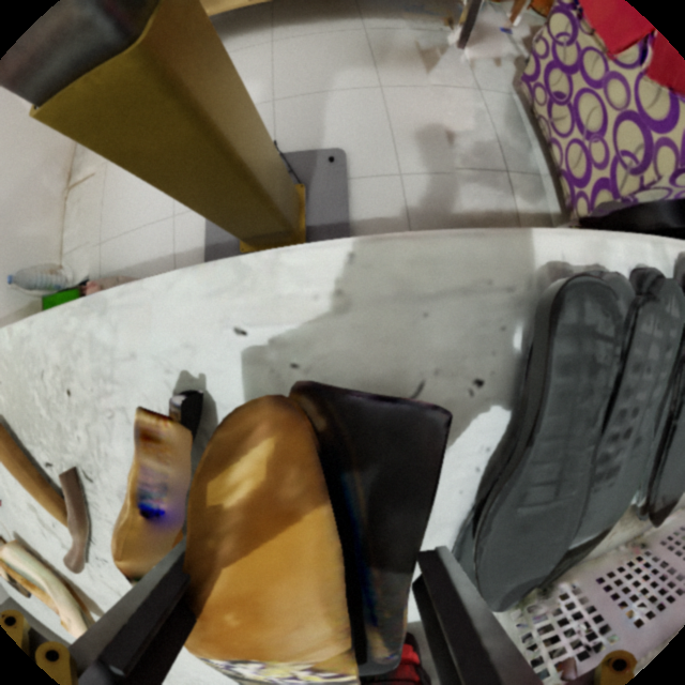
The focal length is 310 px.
Looking at the brown shoe form at pixel x=158, y=512 and the white plastic basket at pixel x=575, y=579, the camera sits closer to the brown shoe form.
How much farther the clear plastic water bottle at pixel x=61, y=282 is than the hammer at pixel x=65, y=511 from the camera: 25.9 inches.
In camera coordinates, the grey rubber outsole at pixel x=549, y=498 has a depth of 5.3 inches.
